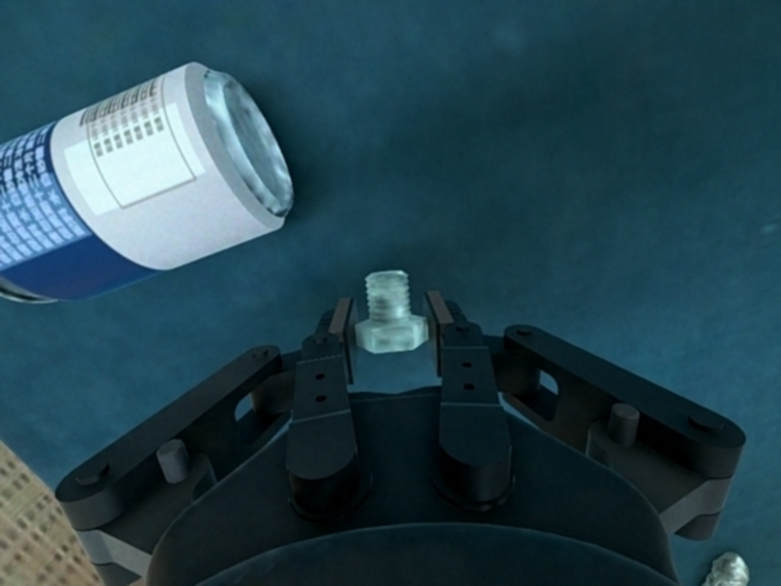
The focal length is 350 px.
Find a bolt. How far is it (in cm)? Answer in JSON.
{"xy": [392, 329], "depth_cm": 13.7}
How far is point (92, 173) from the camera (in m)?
0.111
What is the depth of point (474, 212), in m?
0.183
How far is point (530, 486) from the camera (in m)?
0.060
